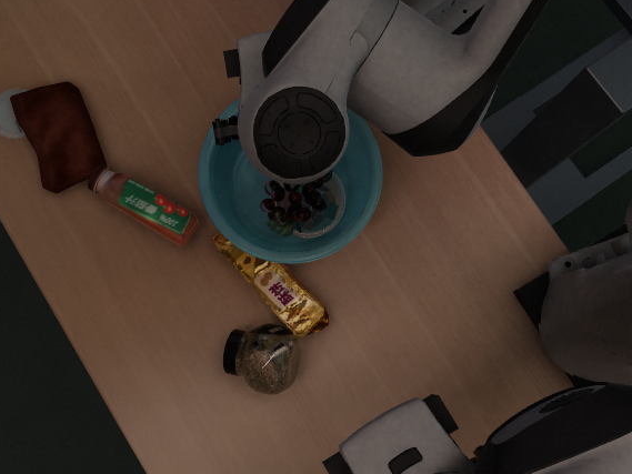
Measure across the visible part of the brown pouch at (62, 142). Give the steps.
Actual size ~ 14.3 cm
Endpoints: (41, 86), (78, 183)
Size in the image = sqrt((78 - 41)**2 + (183 - 86)**2) = 104 px
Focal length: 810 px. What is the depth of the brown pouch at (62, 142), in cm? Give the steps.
Depth = focal length * actual size / size in the image = 810 * 14.3 / 104 = 111.4 cm
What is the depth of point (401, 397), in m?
1.015
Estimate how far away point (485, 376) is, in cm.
102.1
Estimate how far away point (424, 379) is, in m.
1.020
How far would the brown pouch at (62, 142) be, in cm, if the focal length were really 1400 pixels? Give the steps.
Depth = focal length * actual size / size in the image = 1400 * 14.3 / 104 = 192.5 cm
